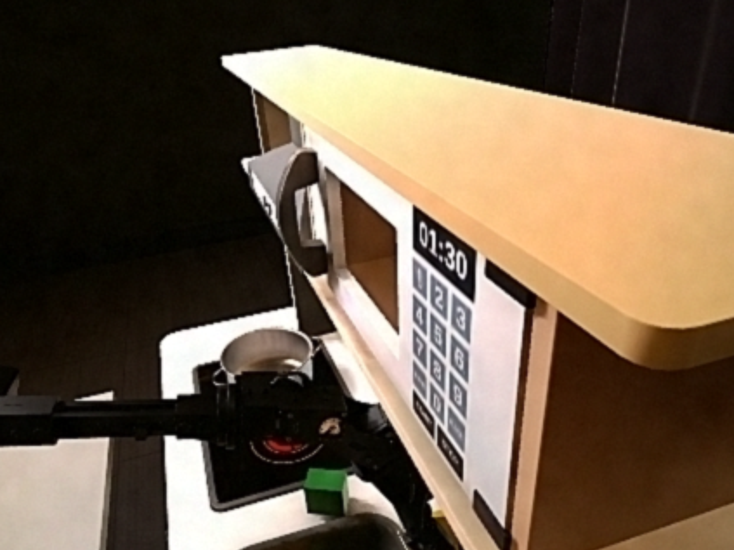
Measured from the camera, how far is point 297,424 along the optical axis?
40.5 cm

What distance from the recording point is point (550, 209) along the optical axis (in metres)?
0.171

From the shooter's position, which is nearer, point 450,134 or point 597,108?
point 450,134

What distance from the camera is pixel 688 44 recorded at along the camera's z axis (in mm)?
1089

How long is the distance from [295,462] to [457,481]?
1.319 feet

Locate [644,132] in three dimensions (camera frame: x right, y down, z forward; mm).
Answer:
(112, -57, 241)

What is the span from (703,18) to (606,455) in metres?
1.116

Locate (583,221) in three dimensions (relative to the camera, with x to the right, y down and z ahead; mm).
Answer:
(59, -15, 161)

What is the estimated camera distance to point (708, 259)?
13.6 cm

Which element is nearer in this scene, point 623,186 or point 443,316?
point 623,186

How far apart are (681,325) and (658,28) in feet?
3.934

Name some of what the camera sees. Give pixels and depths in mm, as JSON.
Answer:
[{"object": "green block", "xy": [332, 491], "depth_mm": 537}]

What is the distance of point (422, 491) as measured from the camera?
0.462 metres

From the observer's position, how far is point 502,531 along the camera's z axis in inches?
8.37

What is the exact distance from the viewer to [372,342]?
33.9 cm

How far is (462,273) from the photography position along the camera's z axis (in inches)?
8.06

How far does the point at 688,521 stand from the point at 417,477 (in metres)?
0.252

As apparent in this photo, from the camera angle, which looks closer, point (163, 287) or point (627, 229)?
point (627, 229)
